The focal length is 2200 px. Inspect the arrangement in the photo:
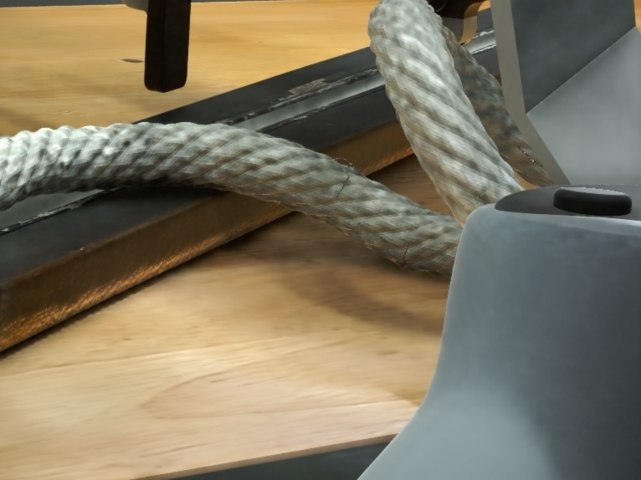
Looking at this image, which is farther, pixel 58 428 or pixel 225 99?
pixel 225 99

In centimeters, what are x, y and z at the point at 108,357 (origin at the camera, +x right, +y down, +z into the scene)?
(-5.0, 2.8, 51.8)

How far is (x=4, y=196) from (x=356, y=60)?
34.7 cm

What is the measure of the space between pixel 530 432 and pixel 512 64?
0.059m

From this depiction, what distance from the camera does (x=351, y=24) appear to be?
110.1 centimetres

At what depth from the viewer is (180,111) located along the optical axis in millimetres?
739

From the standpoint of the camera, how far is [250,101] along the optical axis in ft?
2.510

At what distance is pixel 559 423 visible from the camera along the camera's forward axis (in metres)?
0.225

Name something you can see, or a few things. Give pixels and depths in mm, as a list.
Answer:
- grey rope (453, 109): 543 mm

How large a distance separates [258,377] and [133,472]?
7.4 cm

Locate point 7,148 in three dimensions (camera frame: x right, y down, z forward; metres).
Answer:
(-0.079, -0.023, 0.558)

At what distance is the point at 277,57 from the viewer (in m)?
0.983

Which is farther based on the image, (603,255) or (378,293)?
(378,293)

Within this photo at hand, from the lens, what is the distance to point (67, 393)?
0.489m

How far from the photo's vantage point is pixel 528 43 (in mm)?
265

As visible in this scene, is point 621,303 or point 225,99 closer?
point 621,303

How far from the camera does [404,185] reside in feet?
2.407

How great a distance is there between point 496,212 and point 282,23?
2.788ft
